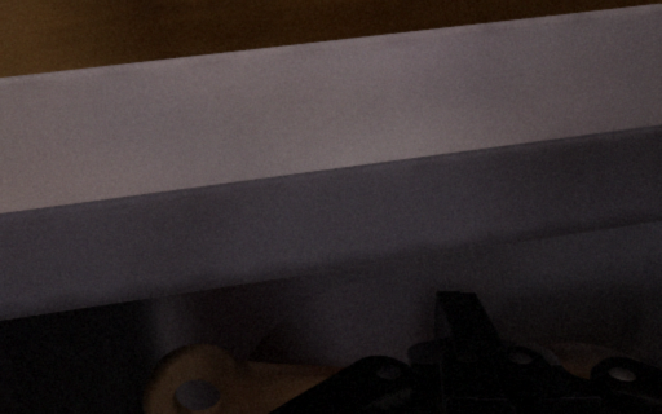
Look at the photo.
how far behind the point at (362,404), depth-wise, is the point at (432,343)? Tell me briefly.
Something like 3.5 centimetres.
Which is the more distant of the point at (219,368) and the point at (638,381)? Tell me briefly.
Looks like the point at (219,368).
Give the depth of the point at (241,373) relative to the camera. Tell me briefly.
About 15.5 centimetres from the camera.
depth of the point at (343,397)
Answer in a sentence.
The point at (343,397) sits about 10.7 centimetres away.
